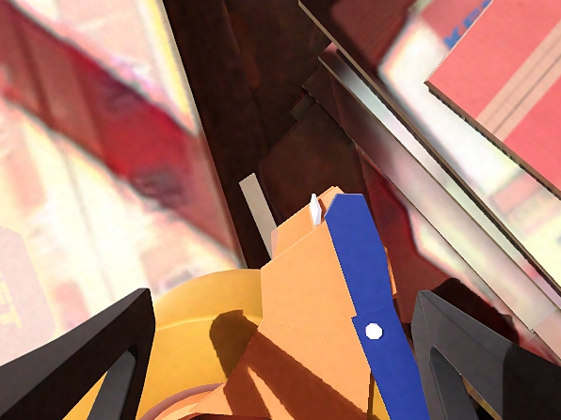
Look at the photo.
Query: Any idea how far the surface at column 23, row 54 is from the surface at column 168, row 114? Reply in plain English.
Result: Going straight from the surface at column 23, row 54 to the surface at column 168, row 114 covers 6.9 centimetres.
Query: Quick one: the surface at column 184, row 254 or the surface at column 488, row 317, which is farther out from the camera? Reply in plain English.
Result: Of the surface at column 488, row 317 and the surface at column 184, row 254, the camera is farther from the surface at column 488, row 317.
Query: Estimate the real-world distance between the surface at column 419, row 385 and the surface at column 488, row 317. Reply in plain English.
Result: A straight line from the surface at column 419, row 385 to the surface at column 488, row 317 would be 24.6 centimetres long.
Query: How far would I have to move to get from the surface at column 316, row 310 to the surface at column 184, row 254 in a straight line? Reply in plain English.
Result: The surface at column 184, row 254 lies at a distance from the surface at column 316, row 310 of about 8.4 centimetres.
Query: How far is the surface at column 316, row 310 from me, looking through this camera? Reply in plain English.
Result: The surface at column 316, row 310 sits 13.4 centimetres from the camera.
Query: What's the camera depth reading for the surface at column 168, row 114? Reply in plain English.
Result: The surface at column 168, row 114 appears at a camera distance of 18.6 centimetres.
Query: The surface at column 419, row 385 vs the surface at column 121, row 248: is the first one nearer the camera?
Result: yes
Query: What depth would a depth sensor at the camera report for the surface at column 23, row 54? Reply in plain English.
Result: The range from the camera to the surface at column 23, row 54 is 18.6 centimetres.
